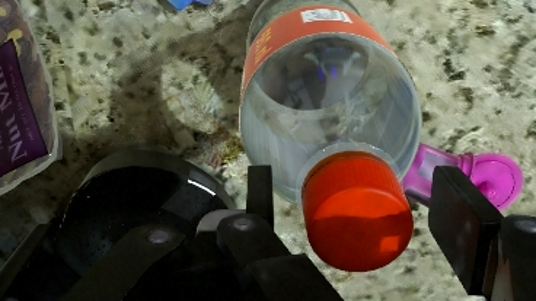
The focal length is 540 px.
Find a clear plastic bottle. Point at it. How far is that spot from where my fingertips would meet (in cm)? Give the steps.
Where the fingertips would meet: at (347, 190), depth ≈ 16.9 cm
Clear plastic bottle: at (299, 112), depth ≈ 17.8 cm
Ahead = object depth - fingertip depth = 17.8 - 16.9 = 0.9 cm
Right of the fingertips ≈ -1.4 cm
Down from the fingertips ≈ -2.5 cm
Distance = sqrt(ahead^2 + right^2 + down^2) = sqrt(0.9^2 + (-1.4)^2 + (-2.5)^2) = 3.0 cm
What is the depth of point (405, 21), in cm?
34.1
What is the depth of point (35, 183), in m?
0.397
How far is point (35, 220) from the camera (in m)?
0.410
